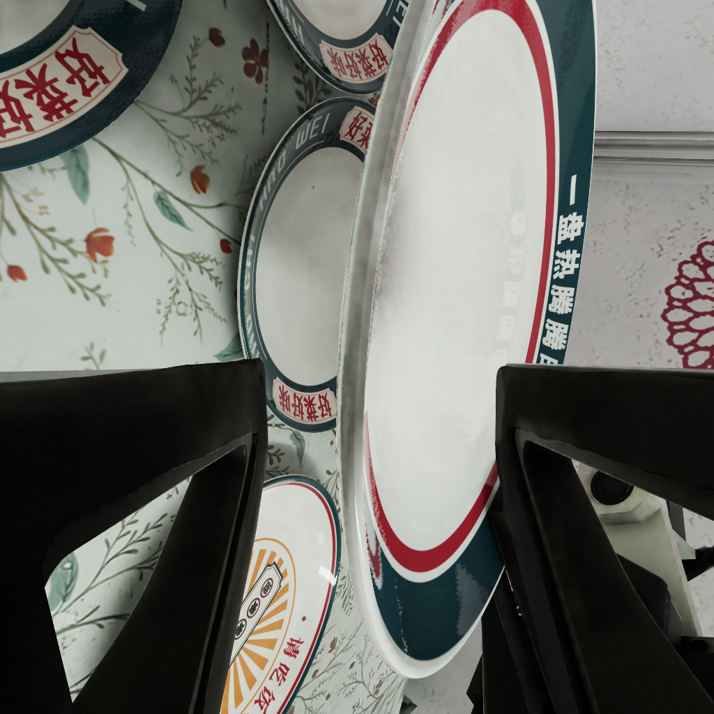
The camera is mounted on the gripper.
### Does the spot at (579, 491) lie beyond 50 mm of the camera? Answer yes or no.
Yes.

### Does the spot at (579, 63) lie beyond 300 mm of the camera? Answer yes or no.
No.

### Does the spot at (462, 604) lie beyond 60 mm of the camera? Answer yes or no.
Yes.

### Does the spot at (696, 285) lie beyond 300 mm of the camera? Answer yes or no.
Yes.

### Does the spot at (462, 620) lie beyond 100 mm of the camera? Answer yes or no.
Yes.

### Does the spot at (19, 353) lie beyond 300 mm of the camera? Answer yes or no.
No.

